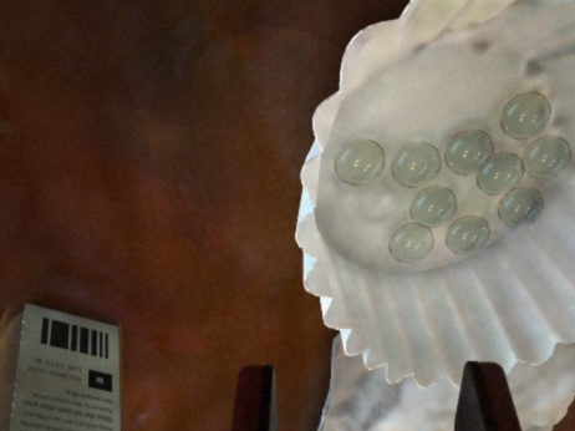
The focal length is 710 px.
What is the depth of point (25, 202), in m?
0.236
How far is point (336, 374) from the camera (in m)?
0.319
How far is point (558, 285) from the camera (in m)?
0.278
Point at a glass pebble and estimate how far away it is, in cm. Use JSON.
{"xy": [512, 213], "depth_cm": 27.1}
